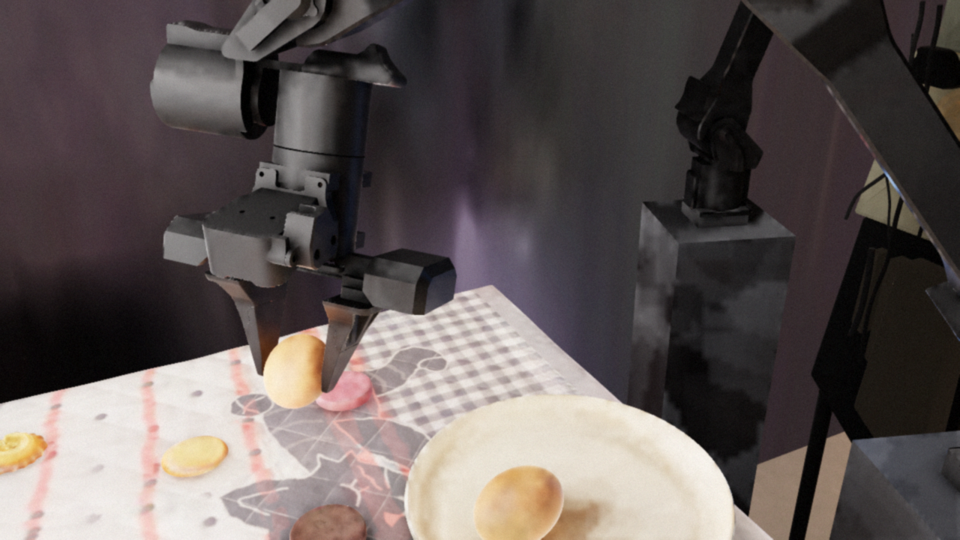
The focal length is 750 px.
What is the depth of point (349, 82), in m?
0.446
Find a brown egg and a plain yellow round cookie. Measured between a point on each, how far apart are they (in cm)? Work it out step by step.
Brown egg: pixel (298, 376), depth ≈ 48.1 cm
Plain yellow round cookie: pixel (192, 460), depth ≈ 51.4 cm
Difference across the image ≈ 10.1 cm
Depth difference = 51.4 - 48.1 = 3.3 cm
Straight-line distance = √(difference across the image² + depth difference²) = √(10.1² + 3.3²) = 10.6 cm
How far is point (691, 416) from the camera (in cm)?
96.7
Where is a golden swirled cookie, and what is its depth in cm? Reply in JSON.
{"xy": [24, 447], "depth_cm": 52.8}
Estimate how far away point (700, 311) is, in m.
0.901
